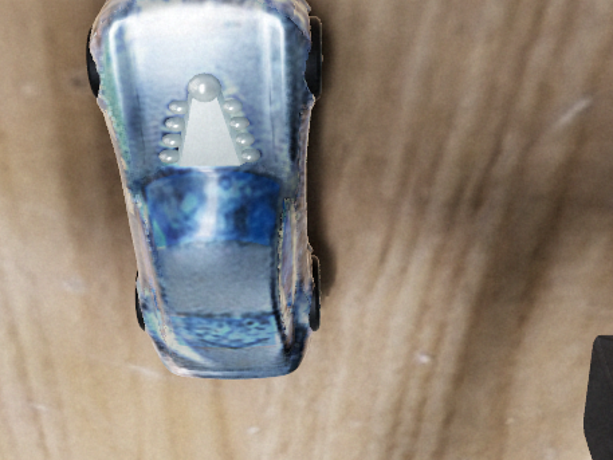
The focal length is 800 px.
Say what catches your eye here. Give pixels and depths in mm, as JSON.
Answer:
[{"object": "blue grey toy car", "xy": [244, 65], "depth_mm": 112}]

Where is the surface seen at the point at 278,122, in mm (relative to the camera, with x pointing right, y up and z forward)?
(-4, 16, 117)

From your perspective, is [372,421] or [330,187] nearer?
[330,187]

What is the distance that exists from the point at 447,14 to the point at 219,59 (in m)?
0.036

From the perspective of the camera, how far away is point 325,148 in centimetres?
13.6

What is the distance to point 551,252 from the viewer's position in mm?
151

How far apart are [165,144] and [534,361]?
3.78 inches

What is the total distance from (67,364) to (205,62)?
8.7 cm

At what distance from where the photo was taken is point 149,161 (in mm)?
121

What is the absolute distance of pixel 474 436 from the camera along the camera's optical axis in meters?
0.186

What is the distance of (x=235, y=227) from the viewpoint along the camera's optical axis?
12.2 cm

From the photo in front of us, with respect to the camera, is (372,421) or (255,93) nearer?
(255,93)

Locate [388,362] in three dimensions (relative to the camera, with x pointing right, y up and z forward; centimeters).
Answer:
(1.8, -2.8, 17.0)

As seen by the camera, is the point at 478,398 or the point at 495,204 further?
the point at 478,398

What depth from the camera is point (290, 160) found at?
121 mm

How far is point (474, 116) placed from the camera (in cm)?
13.2

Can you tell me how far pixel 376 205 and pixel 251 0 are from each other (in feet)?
0.160

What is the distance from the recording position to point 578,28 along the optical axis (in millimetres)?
122
